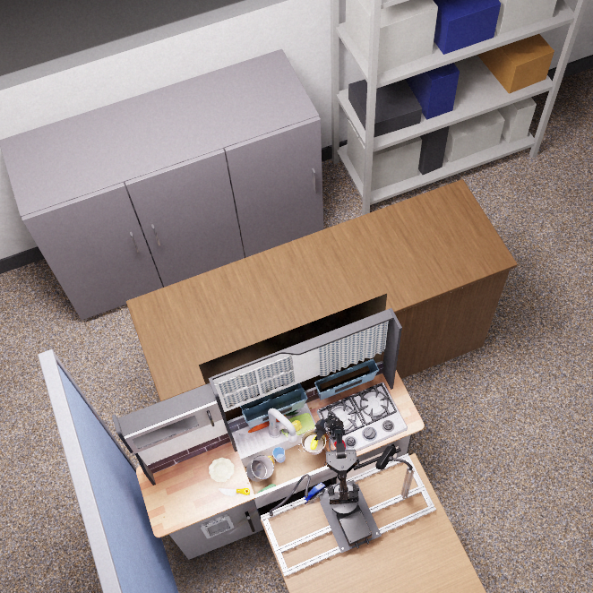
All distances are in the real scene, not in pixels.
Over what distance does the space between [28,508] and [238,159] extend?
1.791m

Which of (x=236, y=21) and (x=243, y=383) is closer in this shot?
(x=243, y=383)

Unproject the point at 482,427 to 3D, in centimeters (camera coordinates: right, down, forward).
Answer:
(84.5, 59.7, 366.5)

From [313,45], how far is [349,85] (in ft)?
0.881

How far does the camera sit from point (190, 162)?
3357mm

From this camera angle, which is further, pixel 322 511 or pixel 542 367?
pixel 542 367

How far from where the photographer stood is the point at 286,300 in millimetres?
3171

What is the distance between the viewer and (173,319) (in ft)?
10.343

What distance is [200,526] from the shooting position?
304.6 cm

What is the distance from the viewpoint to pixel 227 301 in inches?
125.24

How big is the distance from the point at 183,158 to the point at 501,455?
1.901 metres

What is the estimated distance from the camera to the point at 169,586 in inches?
123.22

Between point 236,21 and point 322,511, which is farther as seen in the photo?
point 236,21

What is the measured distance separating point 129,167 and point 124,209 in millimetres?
184

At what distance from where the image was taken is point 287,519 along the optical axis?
9.750 feet

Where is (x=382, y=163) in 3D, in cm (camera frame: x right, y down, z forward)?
(43.1, -66.4, 404.5)

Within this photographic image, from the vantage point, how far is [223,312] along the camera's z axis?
315.8cm

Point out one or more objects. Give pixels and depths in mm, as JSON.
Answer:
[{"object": "plate", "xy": [225, 467], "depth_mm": 3078}, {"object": "tall metal pot", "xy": [265, 466], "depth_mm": 3165}]
